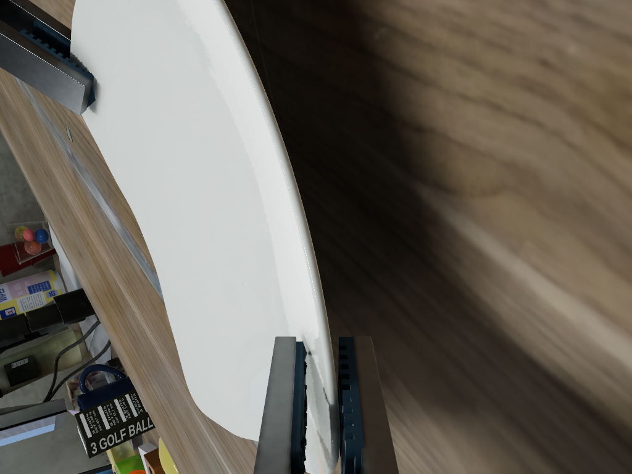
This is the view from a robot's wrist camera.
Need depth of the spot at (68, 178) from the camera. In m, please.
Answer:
0.685
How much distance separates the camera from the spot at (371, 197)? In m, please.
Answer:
0.206
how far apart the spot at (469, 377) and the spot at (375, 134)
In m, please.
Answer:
0.088
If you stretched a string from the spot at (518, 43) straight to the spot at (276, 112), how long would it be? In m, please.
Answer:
0.124
